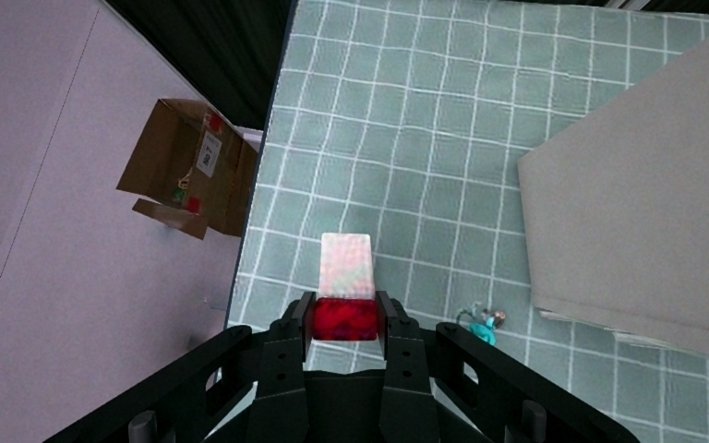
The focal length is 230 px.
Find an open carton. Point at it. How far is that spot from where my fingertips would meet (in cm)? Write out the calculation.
Where the fingertips would meet: pixel (345, 310), depth ≈ 14.2 cm
Open carton: pixel (218, 184), depth ≈ 74.2 cm
Forward = object depth - fingertip depth = 74.2 - 14.2 = 60.0 cm
Right of the fingertips ≈ -42.9 cm
Down from the fingertips ≈ -17.3 cm
Straight-line distance = sqrt(forward^2 + right^2 + down^2) = sqrt(60.0^2 + (-42.9)^2 + (-17.3)^2) = 75.8 cm
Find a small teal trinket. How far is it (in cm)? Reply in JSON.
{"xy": [480, 329], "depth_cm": 20.3}
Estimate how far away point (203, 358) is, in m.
0.08
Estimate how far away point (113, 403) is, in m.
0.06
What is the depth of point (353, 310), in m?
0.14
